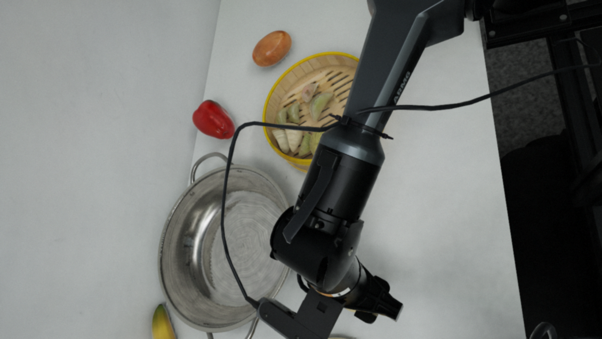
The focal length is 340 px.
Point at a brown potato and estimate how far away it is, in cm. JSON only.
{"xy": [273, 54], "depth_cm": 71.1}
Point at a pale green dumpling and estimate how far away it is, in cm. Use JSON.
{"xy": [314, 106], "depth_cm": 60.8}
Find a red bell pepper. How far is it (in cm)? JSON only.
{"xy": [204, 117], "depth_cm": 69.1}
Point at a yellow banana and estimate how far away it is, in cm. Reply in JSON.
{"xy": [162, 321], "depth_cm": 62.1}
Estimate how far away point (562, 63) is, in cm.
52.7
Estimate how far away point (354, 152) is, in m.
0.259
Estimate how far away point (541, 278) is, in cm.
87.5
